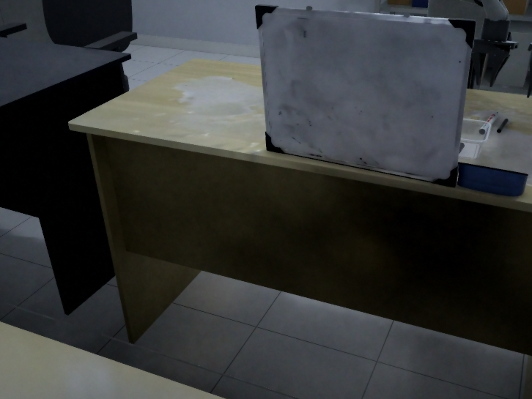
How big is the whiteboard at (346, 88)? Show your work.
Physical size ≈ 39.8 cm
Edge pixels: (262, 78), (465, 103)
Size in pixels = sqrt((465 - 262)^2 + (103 - 78)^2) = 205 px
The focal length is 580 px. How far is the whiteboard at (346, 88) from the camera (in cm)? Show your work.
Depth = focal length * physical size / size in pixels = 580 * 39.8 / 205 = 112.6 cm
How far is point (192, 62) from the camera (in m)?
1.849
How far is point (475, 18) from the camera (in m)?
1.606
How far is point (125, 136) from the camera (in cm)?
136.5
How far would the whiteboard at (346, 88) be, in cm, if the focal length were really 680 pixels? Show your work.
Depth = focal length * physical size / size in pixels = 680 * 39.8 / 205 = 132.0 cm
